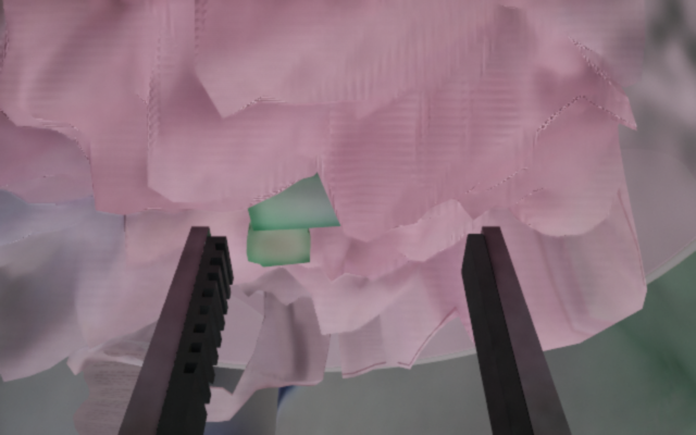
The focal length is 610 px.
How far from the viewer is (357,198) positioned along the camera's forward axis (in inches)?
3.97

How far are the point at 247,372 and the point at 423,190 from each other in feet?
0.353

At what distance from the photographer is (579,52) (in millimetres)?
114

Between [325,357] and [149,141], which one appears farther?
[325,357]

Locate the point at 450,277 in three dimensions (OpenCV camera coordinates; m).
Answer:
(0.031, 0.018, 0.185)

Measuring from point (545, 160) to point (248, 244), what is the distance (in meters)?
0.074

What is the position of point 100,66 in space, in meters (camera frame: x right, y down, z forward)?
(-0.047, -0.028, 0.115)

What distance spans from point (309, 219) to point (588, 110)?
0.066 metres

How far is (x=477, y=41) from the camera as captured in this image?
4.69 inches

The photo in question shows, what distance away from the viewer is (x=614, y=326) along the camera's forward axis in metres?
0.199

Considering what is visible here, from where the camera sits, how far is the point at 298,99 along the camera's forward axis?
0.085 meters

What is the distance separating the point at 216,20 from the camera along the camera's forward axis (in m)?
0.079

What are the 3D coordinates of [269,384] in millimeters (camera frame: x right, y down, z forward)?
(-25, 52, 191)

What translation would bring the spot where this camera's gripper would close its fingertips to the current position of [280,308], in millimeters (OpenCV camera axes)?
(-21, 22, 71)

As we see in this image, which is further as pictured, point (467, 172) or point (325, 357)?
point (325, 357)

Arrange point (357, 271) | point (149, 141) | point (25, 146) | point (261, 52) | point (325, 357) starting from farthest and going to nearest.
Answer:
1. point (325, 357)
2. point (357, 271)
3. point (25, 146)
4. point (149, 141)
5. point (261, 52)

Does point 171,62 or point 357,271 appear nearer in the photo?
point 171,62

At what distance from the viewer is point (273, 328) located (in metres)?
0.194

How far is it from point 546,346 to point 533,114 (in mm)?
73

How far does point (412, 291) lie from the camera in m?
0.189

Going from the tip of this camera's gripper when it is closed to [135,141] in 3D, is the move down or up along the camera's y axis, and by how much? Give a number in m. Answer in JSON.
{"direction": "up", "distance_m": 0.022}

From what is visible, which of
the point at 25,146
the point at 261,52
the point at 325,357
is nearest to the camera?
the point at 261,52

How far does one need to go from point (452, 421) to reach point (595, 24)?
13.1cm

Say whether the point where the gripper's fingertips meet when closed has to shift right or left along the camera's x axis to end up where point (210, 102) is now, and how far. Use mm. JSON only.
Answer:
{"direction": "left", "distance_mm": 23}

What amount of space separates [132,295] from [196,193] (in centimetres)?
6.4

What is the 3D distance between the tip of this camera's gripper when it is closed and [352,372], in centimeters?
7.2

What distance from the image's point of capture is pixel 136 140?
0.118m
